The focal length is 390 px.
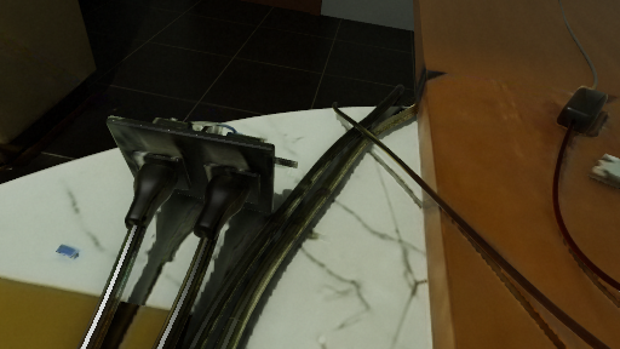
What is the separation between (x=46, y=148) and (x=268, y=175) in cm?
148.6

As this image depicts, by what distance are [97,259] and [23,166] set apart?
4.536 ft

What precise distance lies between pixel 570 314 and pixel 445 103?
0.208 metres

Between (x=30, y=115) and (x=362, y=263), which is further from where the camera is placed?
(x=30, y=115)

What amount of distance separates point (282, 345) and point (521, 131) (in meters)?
0.265

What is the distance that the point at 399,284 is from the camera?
24.1 centimetres

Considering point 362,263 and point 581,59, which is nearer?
point 362,263

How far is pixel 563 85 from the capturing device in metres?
0.415

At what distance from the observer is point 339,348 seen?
0.678ft

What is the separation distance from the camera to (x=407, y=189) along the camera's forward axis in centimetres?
31.0

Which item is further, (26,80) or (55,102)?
(55,102)

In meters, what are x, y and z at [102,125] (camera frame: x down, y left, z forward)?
(-0.192, 0.814, 1.535)

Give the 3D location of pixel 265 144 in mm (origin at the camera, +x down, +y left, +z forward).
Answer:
(-17, 25, 224)

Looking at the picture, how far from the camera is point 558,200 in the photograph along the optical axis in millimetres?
261

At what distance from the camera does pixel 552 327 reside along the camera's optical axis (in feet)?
0.634

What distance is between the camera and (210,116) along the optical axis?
1657mm

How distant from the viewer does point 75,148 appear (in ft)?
4.657
